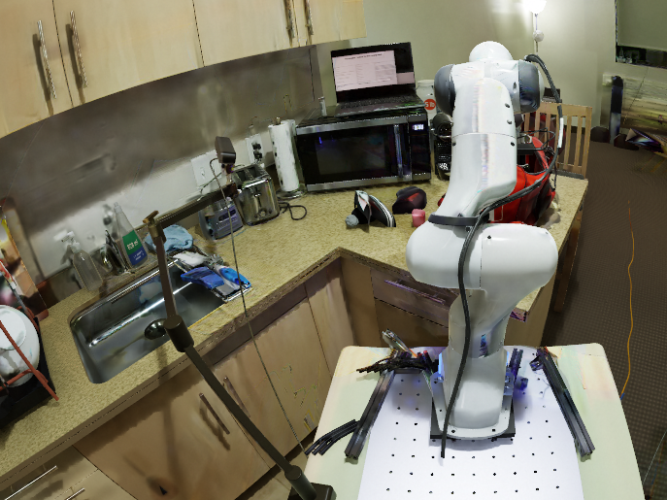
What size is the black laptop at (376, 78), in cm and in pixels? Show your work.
Physical size ≈ 35.5 cm
Edges: (335, 84), (414, 74)
Size in pixels = √((414 - 335)² + (84 - 74)²) = 80 px
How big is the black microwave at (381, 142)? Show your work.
Physical size ≈ 50.7 cm
Edges: (299, 151), (428, 138)
Size in pixels = √((428 - 299)² + (151 - 138)²) = 130 px
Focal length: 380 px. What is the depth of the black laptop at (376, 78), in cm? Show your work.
Distance = focal length · physical size / size in pixels = 380 · 35.5 / 80 = 168.6 cm
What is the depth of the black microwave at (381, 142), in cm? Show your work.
Distance = focal length · physical size / size in pixels = 380 · 50.7 / 130 = 148.2 cm
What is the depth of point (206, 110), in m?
1.370
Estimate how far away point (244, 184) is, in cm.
128.7
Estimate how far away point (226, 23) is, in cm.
103.0
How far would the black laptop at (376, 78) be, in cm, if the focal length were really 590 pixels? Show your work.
Distance = focal length · physical size / size in pixels = 590 · 35.5 / 80 = 261.8 cm
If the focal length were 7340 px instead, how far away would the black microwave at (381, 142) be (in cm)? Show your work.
Distance = focal length · physical size / size in pixels = 7340 · 50.7 / 130 = 2862.6 cm
